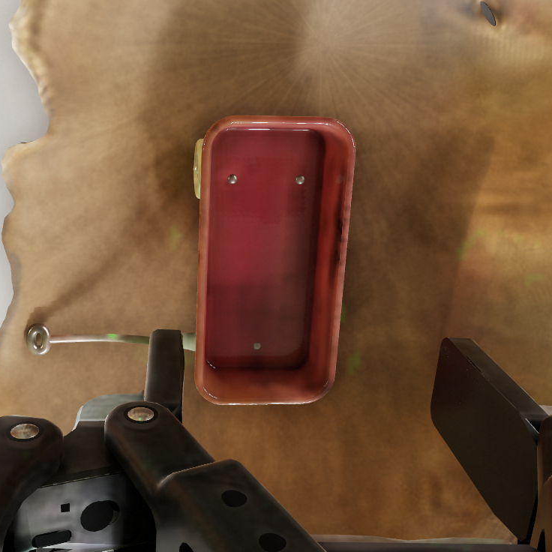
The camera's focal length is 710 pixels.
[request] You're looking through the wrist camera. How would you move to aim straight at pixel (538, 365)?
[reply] Right: 104 mm; down: 42 mm
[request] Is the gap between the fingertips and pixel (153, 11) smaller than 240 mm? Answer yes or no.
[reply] Yes
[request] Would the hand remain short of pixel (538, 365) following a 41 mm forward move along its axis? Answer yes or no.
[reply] Yes
